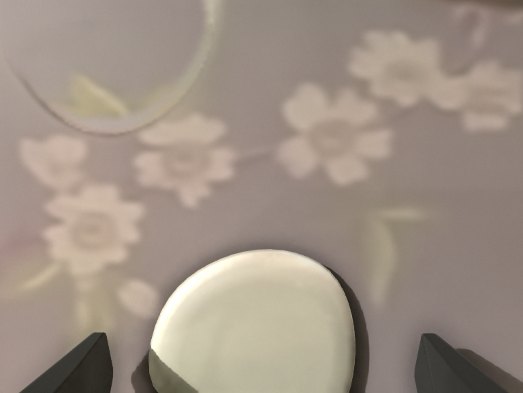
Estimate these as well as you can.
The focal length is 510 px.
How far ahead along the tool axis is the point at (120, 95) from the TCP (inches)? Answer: 1.5 inches.
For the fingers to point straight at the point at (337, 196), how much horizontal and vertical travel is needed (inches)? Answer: 0.8 inches right / 1.1 inches up.
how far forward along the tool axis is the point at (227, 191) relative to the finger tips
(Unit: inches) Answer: 1.1 inches.
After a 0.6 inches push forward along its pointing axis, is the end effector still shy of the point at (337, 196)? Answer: Yes.
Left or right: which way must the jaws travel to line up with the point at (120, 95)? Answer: Left.
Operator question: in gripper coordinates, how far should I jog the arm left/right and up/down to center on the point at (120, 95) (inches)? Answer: 1.4 inches left / 2.0 inches up.
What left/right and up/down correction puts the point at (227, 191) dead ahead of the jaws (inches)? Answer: 0.4 inches left / 1.1 inches up.
